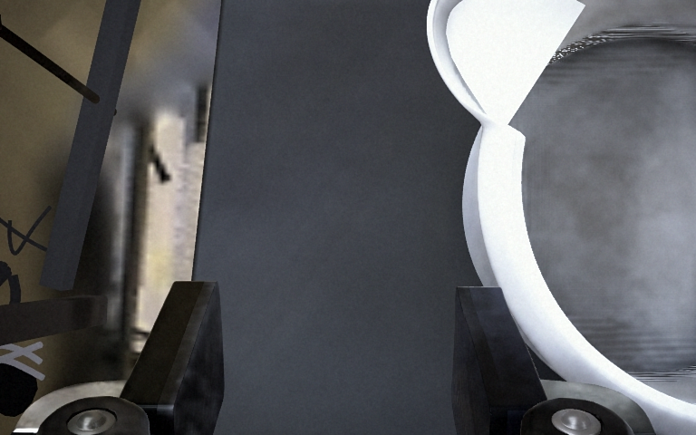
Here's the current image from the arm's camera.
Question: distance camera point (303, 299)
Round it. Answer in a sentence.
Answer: The z-distance from the camera to point (303, 299) is 36 centimetres.

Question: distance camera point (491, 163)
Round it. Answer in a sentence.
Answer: The z-distance from the camera to point (491, 163) is 19 centimetres.

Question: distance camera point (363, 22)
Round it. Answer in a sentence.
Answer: The z-distance from the camera to point (363, 22) is 36 centimetres.

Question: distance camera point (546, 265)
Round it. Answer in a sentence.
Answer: The z-distance from the camera to point (546, 265) is 32 centimetres.

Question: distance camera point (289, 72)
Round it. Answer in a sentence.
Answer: The z-distance from the camera to point (289, 72) is 36 centimetres.

